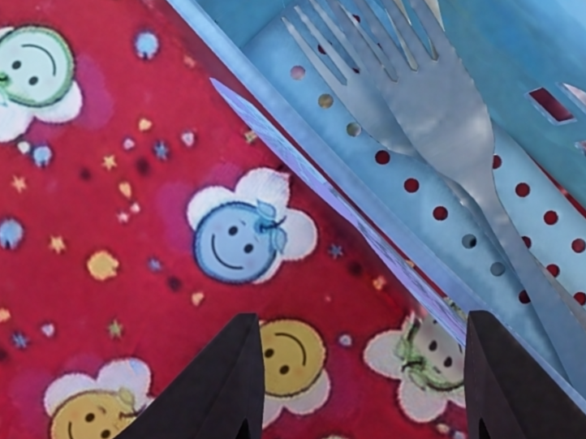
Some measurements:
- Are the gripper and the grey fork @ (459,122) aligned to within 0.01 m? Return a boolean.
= False
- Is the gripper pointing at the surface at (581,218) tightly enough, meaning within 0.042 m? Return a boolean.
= False
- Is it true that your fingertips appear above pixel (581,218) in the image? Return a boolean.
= False
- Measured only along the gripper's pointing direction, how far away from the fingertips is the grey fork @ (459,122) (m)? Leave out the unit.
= 0.101
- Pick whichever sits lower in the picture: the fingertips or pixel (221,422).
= Pixel (221,422)
